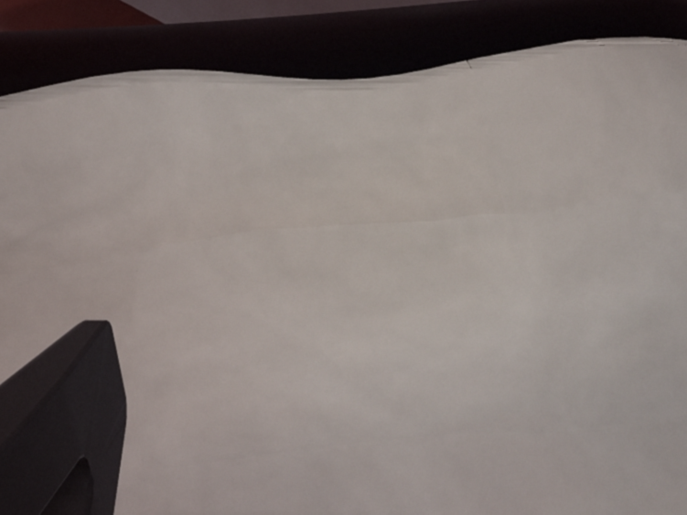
The side-to-side move that centers the gripper on the surface at [526, 502] is 0.015 metres right.
The along-axis distance from the fingertips to the surface at [526, 502] works out to 0.062 metres.
